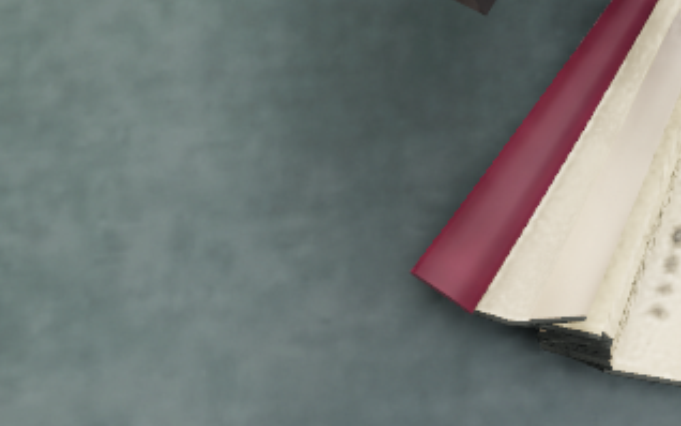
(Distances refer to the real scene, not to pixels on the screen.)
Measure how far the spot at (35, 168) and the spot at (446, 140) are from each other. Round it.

17 centimetres

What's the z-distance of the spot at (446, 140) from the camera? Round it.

210 centimetres

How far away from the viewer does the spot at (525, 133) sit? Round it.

208 centimetres

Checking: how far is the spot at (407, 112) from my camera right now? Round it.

211 centimetres

